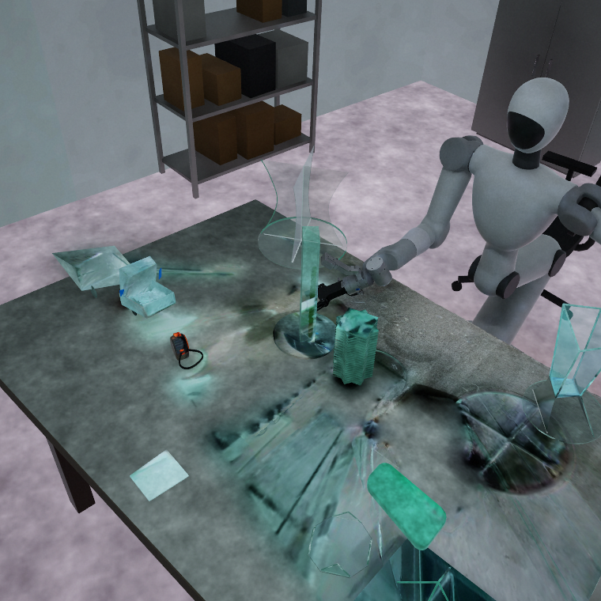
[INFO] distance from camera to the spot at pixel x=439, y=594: 1.4 m
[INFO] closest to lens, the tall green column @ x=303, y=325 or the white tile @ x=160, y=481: the white tile
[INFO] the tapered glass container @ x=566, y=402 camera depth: 1.8 m
